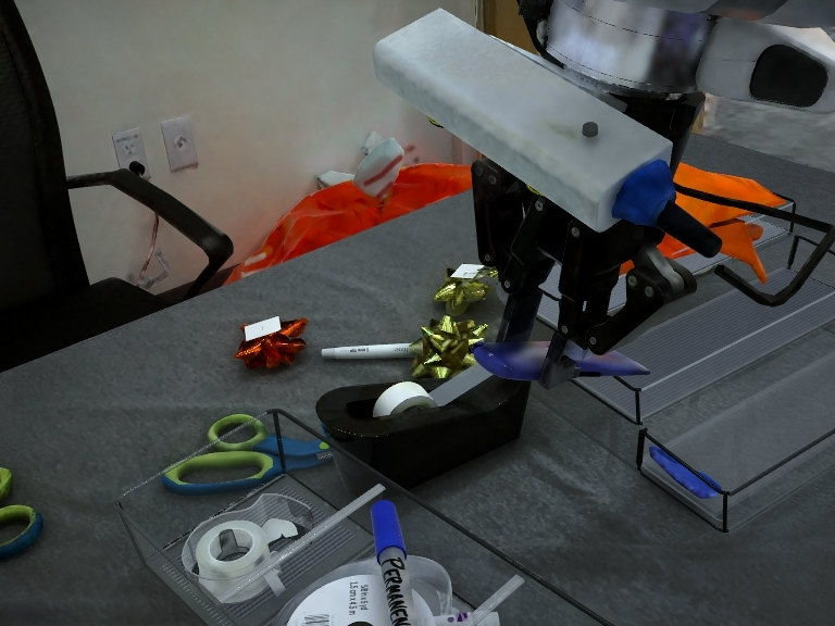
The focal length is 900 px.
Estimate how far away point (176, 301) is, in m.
1.437
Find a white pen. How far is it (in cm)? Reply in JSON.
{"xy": [387, 349], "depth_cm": 75.9}
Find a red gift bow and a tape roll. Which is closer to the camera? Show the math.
Red gift bow: at (260, 345), depth ≈ 75.1 cm
Tape roll: at (410, 391), depth ≈ 61.2 cm
Comparison: 61.2 < 75.1
Answer: tape roll
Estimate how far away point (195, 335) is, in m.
0.820
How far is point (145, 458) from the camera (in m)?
0.673
